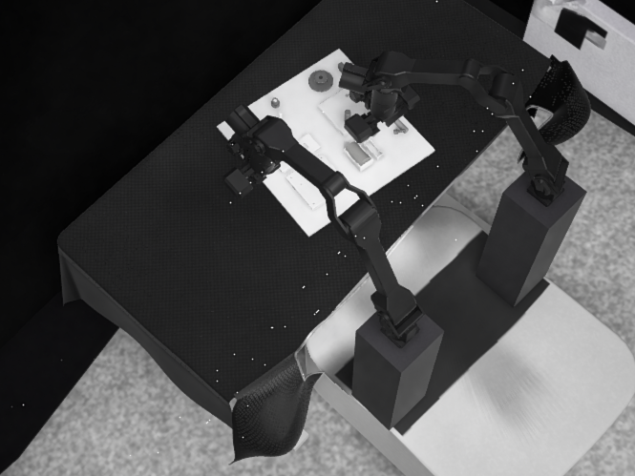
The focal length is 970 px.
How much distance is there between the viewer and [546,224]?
2.29 metres

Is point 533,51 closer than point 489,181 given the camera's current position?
Yes

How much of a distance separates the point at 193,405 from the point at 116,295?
0.80 meters

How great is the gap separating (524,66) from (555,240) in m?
0.45

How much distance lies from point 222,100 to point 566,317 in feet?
3.69

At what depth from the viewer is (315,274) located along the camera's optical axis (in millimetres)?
2239

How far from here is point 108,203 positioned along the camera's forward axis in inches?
91.64

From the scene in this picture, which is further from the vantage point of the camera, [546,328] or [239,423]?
[546,328]

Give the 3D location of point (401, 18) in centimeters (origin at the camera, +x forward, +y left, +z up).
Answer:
(255.8, -21.9, 57.4)

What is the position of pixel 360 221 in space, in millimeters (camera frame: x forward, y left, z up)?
(1891, -83, 31)

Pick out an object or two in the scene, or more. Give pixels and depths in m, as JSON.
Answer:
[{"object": "white carton", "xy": [628, 67], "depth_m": 3.138}]

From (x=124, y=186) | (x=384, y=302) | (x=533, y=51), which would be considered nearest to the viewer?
(x=384, y=302)

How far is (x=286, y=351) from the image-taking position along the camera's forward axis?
7.077 feet

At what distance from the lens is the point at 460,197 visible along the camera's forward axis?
322.5 cm

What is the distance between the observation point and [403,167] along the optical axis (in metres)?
2.35

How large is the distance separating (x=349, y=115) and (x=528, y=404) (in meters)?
0.92

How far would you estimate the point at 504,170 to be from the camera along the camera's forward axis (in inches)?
128.70

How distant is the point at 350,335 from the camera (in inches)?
106.20
